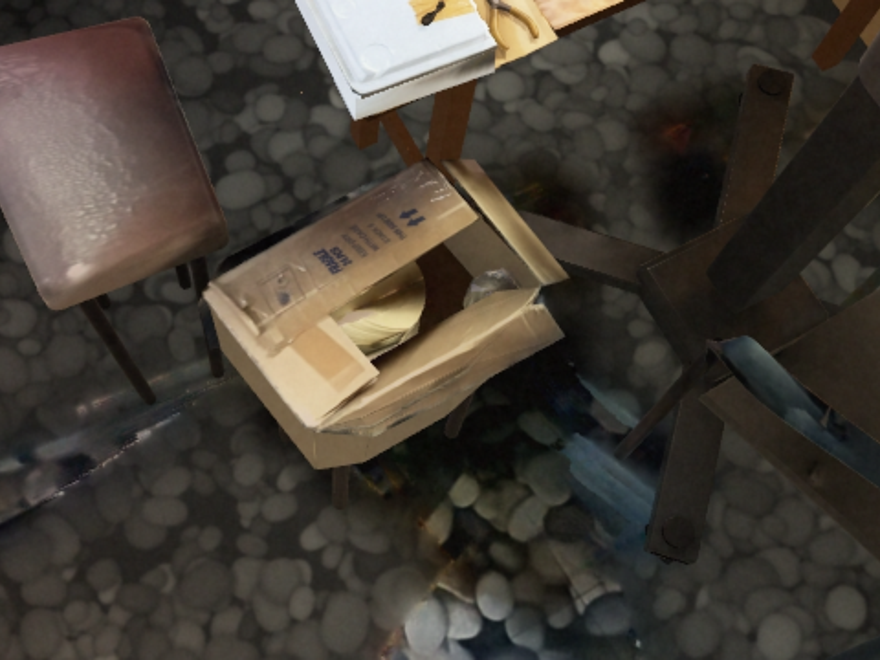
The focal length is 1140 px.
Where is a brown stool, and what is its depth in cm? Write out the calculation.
Position in the image: (50, 145)
Edge pixels: (18, 243), (205, 169)
Span in the image = √((205 - 18)² + (243 - 169)²) = 201 px
Actual span ≈ 26.4 cm
Depth = focal length × actual span / span in the image = 1140 × 26.4 / 201 = 149.7 cm
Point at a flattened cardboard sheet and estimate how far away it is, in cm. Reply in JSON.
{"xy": [530, 44], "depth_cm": 154.3}
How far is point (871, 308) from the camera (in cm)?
184.2
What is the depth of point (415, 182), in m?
1.611
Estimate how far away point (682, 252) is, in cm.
218.3
